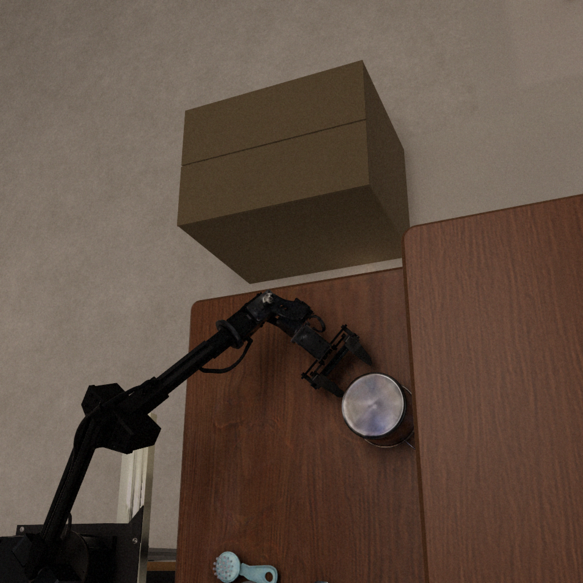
What's the as-the-crow-flies distance from the point at (425,456) to the light blue brush at (229,566)? Report lengths in mm. Number only. Answer: 348
Depth of the point at (214,397) from the viewer? Report lengths in mm. Number only. Answer: 1075
Estimate the distance from the camera to the light blue brush at (229,566). Report lengths in mm. Number only. Answer: 938
Compute the norm of the vector from the point at (574,356) to the point at (415,476). Report lengths in mm. Number only. Answer: 277
What is the direct line distance between the point at (295,404) and the point at (20,528)? Report lengths in mm. Number only. Answer: 502
From where this photo was taken, how far away is the point at (20,528)? Report lengths in mm. Number only. Answer: 1086
Taking depth into account, what's the distance between the point at (448,496) and the point at (214,397)? Report lengths in mm. Number only. Answer: 442
Find the depth of the point at (415,476). Report lengths in mm. Number only. Answer: 907
